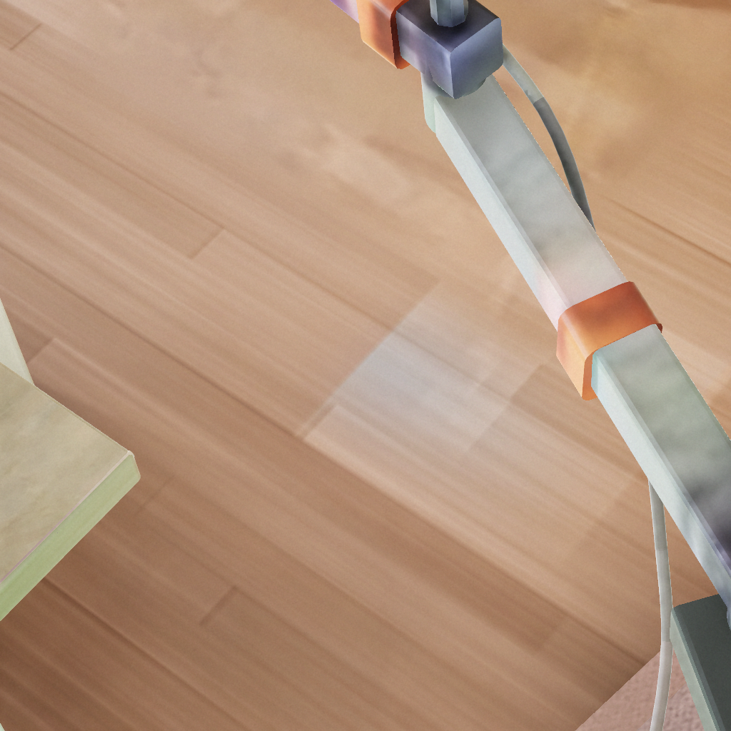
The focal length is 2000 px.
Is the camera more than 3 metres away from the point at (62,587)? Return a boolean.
false
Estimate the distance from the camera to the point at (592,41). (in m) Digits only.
2.41
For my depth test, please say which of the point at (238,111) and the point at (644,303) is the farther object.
point at (238,111)
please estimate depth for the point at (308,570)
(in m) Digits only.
2.02
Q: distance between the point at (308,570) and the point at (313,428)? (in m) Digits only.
0.17
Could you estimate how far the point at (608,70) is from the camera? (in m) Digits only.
2.38
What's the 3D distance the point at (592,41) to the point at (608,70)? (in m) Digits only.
0.05
